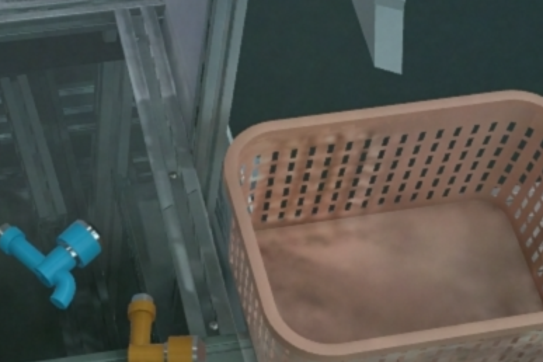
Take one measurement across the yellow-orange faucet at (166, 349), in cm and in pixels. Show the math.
True size ~ 7.4 cm
Edges: (129, 343), (206, 356)
Size in pixels = sqrt((206 - 129)**2 + (356 - 343)**2) = 78 px
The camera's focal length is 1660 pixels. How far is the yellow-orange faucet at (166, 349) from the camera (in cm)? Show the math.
Depth = focal length * true size / size in pixels = 1660 * 7.4 / 78 = 157.5 cm
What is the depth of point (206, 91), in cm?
158.6
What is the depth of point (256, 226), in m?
1.644
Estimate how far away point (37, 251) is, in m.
1.585
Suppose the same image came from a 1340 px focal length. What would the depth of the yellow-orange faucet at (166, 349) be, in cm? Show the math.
Depth = focal length * true size / size in pixels = 1340 * 7.4 / 78 = 127.1 cm
